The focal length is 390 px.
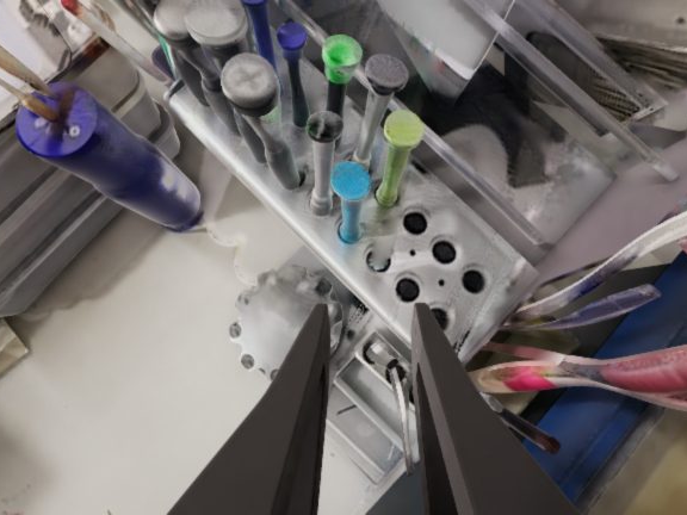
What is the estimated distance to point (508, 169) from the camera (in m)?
0.218

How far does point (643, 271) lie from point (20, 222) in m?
0.349

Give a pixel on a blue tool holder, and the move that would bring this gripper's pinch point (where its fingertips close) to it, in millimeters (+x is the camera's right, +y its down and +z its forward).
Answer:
[100,147], offset (-118, -66, 78)

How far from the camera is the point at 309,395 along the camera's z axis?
0.077 meters

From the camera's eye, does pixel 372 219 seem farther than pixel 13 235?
No

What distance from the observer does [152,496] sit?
0.888ft

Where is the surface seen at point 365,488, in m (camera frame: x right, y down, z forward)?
(0.015, 0.156, 0.265)

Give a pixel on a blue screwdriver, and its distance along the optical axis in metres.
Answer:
[352,190], 0.128 metres

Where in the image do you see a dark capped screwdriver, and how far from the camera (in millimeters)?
(389, 81), 134 millimeters

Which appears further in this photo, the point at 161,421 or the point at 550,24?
the point at 161,421

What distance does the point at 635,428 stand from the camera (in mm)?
134

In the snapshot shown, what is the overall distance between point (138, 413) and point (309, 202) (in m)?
0.198

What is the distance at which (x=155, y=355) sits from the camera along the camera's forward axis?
0.930ft

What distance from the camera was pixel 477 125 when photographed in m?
0.223

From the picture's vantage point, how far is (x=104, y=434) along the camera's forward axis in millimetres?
278

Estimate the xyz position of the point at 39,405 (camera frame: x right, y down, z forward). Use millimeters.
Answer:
(-207, 102, 282)

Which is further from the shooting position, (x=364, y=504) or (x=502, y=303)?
(x=364, y=504)

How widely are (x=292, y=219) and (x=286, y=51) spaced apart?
3.08 inches

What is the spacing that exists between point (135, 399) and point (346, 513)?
164 millimetres

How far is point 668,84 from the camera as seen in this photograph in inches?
6.45
